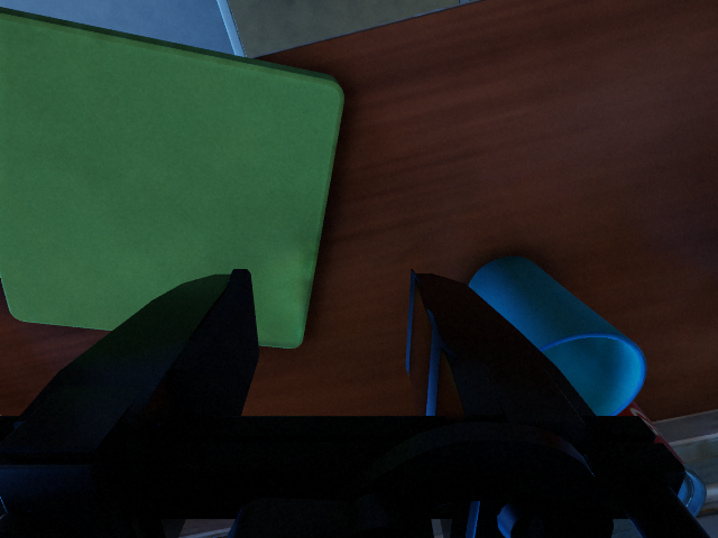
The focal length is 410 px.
- Between the surface at [330, 378] and the surface at [174, 91], which is nearer the lens? Tell me briefly.
- The surface at [174, 91], by the look of it.
- What depth would a depth sensor at the camera report for the surface at [521, 249], in mm? Answer in a sentence.
- It's 153 millimetres away.
- Which of the surface at [582, 98] and the surface at [394, 352] is at the front, depth-wise? Answer in a sentence.
- The surface at [582, 98] is nearer the lens.
- Report the depth value at the surface at [53, 173]. Measure in mm. Tell me briefly.
- Roughly 122 millimetres from the viewpoint.
- depth of the surface at [600, 117]
Measure in mm. Tell me briefly.
- Approximately 130 millimetres.
- Determine the distance from the surface at [600, 117] to the surface at [521, 249]. Measure in mm. Answer in a sentence.
- It's about 50 millimetres.
- dist the surface at [53, 173] to the surface at [174, 91], in mm? Tell me briefly.
- About 46 millimetres.
